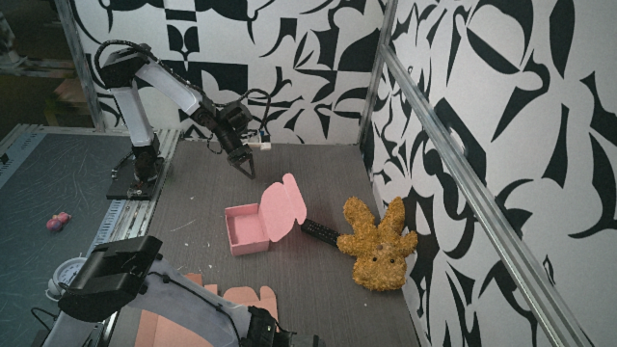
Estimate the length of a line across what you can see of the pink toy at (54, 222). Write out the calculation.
Actual size ≈ 6.2 cm
Endpoints: (48, 228), (66, 213)
Apparent size = √((66 − 48)² + (228 − 213)²) = 23 px
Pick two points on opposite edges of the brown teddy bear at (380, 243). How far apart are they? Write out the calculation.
Actual size ≈ 22.2 cm
Endpoints: (336, 243), (417, 243)
Apparent size = 417 − 336 = 81 px
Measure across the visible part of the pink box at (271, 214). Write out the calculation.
Actual size ≈ 25.0 cm
Endpoints: (228, 239), (302, 197)
Apparent size = √((302 − 228)² + (239 − 197)²) = 85 px
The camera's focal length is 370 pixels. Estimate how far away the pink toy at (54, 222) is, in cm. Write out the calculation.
Distance = focal length × actual size ÷ apparent size = 370 × 6.2 ÷ 23 = 99.7 cm
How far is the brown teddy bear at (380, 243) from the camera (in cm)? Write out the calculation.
Distance = focal length × actual size ÷ apparent size = 370 × 22.2 ÷ 81 = 101.4 cm
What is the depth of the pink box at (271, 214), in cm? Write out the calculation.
Distance = focal length × actual size ÷ apparent size = 370 × 25.0 ÷ 85 = 108.8 cm
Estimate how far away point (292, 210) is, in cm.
103.1
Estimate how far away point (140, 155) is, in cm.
110.7
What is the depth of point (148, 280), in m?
0.490
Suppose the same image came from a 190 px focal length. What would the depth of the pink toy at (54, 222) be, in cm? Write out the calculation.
Distance = focal length × actual size ÷ apparent size = 190 × 6.2 ÷ 23 = 51.2 cm
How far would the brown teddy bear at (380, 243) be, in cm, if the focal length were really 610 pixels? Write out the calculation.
Distance = focal length × actual size ÷ apparent size = 610 × 22.2 ÷ 81 = 167.2 cm
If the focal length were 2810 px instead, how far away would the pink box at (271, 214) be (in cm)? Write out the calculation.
Distance = focal length × actual size ÷ apparent size = 2810 × 25.0 ÷ 85 = 826.5 cm
